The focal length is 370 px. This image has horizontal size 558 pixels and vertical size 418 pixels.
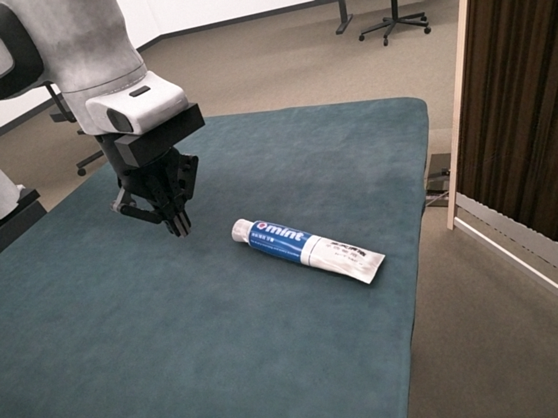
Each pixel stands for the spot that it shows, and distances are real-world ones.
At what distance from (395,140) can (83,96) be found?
0.479 meters

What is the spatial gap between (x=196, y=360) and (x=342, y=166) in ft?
1.223

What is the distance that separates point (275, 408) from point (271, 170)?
0.414 m

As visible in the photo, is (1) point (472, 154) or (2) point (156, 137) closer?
(2) point (156, 137)

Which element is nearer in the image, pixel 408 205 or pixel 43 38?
pixel 43 38

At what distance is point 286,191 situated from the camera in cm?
59.9

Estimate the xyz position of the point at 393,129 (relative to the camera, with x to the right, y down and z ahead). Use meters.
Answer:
(0.205, -0.142, 0.668)

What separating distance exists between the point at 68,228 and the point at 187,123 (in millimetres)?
434

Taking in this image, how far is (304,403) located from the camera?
0.332m

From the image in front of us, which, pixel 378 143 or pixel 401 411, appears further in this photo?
pixel 378 143

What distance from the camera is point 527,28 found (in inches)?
32.32

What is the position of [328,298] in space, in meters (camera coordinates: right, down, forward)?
(0.056, 0.100, 0.415)

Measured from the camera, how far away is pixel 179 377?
38.4 cm

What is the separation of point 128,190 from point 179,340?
18.1cm

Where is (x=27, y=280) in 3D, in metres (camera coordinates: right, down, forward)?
(-0.398, 0.113, 0.588)

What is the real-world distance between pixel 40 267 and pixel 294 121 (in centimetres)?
54.7

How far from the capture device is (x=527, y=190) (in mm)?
1011

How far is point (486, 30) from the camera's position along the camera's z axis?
3.008 feet

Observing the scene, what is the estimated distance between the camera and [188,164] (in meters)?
0.486

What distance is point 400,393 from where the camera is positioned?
31.9cm

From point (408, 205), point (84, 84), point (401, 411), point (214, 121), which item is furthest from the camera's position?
point (214, 121)

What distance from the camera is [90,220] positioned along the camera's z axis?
0.688 metres

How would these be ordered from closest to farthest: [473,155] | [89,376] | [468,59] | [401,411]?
[401,411] < [89,376] < [468,59] < [473,155]
